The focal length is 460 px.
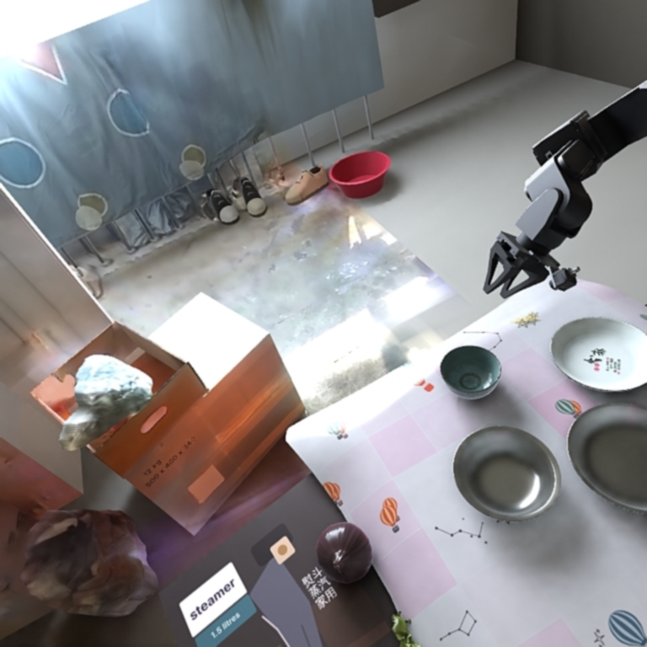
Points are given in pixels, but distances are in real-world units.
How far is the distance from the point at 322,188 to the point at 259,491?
66.15 inches

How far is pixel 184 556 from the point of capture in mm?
1296

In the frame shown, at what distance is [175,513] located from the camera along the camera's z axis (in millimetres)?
1236

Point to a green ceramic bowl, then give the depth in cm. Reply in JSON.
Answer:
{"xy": [467, 376], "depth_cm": 91.6}

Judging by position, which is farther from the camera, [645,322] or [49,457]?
[49,457]

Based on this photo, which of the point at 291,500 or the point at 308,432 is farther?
the point at 308,432

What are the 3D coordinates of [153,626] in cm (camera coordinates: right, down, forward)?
(-43.9, 78.2, 118.7)

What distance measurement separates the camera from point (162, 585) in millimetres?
1254

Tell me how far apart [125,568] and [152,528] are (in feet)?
0.694

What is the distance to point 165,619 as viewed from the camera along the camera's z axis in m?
1.192

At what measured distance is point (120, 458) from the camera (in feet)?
3.377

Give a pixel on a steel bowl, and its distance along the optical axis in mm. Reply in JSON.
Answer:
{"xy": [529, 482], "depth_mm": 756}

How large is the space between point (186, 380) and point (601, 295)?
0.956 meters

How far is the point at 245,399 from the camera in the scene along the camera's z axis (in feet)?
4.235

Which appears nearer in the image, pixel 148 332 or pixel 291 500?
pixel 291 500

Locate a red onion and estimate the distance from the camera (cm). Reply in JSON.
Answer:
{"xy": [341, 545], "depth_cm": 73.0}

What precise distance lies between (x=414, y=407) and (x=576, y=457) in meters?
0.287

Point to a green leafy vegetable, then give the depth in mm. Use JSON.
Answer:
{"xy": [402, 635], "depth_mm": 682}

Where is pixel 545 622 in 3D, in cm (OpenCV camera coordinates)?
(30.4, 40.8, 62.8)

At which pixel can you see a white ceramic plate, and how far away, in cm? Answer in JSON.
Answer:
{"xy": [605, 347], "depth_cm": 88.8}

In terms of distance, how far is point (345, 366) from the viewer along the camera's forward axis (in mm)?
1627

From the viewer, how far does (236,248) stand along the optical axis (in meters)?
2.307
